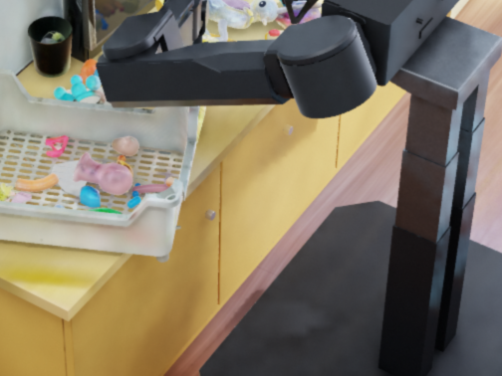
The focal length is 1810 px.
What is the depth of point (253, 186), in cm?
344.8
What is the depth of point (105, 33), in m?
3.351
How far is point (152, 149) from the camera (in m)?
3.154
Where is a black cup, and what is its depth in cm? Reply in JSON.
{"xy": [54, 64], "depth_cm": 330.8}
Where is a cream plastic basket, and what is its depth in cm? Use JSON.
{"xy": [158, 219], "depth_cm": 292.1}
